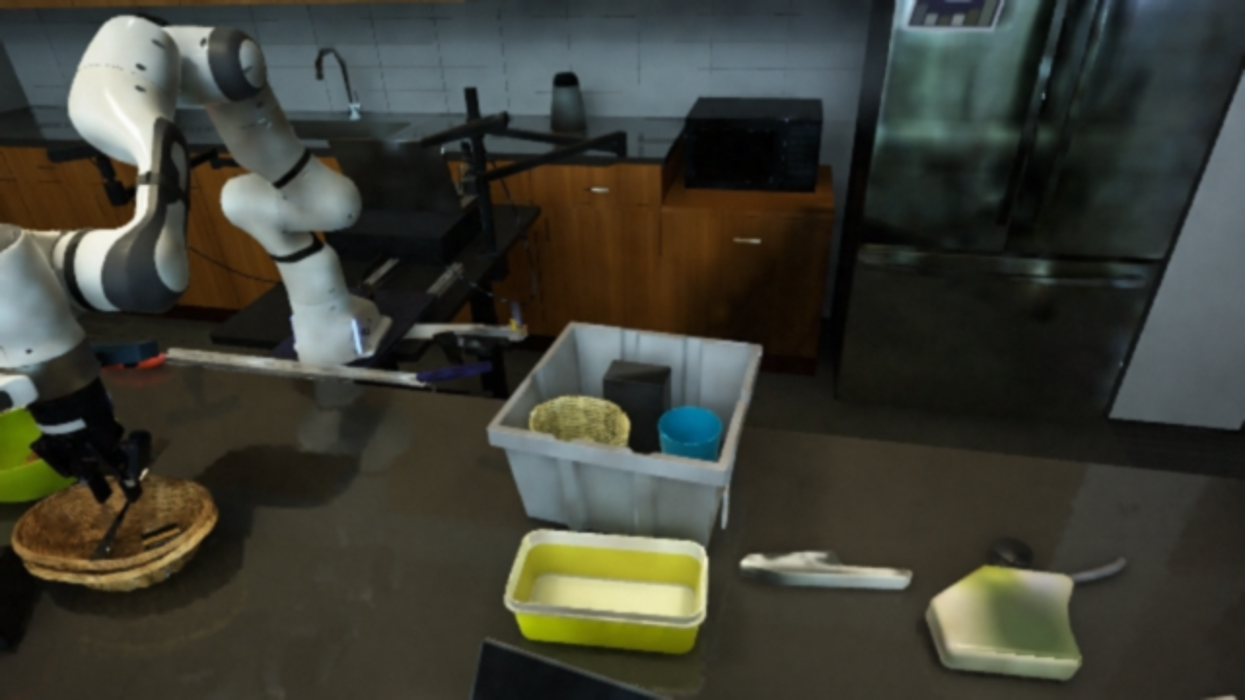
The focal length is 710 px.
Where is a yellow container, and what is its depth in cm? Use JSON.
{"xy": [600, 586], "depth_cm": 87.1}
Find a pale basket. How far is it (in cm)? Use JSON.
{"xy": [578, 415], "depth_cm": 100.6}
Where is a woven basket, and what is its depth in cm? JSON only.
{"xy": [109, 584], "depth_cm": 86.0}
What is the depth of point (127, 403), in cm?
126.1
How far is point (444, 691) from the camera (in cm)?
76.0
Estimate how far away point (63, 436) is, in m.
0.814
